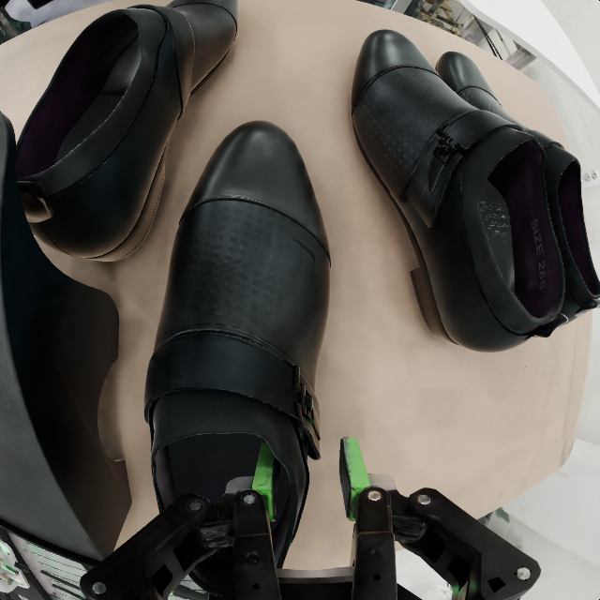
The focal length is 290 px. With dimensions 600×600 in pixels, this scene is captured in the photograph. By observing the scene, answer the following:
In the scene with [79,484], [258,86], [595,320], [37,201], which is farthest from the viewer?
[595,320]

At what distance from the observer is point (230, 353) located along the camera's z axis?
0.098m

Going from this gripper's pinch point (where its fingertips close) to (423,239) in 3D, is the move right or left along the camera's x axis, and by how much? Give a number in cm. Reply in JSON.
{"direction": "right", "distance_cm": 7.1}

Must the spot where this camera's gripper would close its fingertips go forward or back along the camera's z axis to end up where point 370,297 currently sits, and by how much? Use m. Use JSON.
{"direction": "forward", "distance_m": 0.063}

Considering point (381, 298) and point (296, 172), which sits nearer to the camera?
point (296, 172)

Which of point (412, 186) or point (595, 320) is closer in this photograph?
point (412, 186)

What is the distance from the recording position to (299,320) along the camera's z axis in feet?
0.447

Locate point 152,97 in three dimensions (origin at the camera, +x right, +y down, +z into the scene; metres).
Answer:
(-0.070, -0.097, 0.103)

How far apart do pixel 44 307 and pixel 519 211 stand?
269mm

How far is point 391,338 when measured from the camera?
200 mm

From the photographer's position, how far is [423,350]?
0.674ft

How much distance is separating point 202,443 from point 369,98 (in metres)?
0.246

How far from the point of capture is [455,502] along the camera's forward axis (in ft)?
0.709

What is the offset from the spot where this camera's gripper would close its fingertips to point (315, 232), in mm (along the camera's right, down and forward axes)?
(3, -116, 22)

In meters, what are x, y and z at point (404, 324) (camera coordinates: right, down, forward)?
(0.076, 0.018, 0.202)

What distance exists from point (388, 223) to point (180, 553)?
0.746 ft

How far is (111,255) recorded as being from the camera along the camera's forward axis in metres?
0.143

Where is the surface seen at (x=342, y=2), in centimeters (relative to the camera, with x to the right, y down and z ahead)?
(4.7, -33.0, 20.0)

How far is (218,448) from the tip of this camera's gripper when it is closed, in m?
0.053

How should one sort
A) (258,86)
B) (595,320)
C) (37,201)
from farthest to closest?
(595,320) → (258,86) → (37,201)

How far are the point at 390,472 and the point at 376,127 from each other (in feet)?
0.851

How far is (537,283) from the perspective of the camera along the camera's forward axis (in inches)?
5.74

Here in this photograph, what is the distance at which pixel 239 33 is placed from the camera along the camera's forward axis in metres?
0.180

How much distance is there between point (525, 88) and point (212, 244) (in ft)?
1.562

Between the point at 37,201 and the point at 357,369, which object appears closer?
the point at 37,201

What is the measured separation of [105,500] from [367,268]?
0.237 m

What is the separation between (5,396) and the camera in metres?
0.070
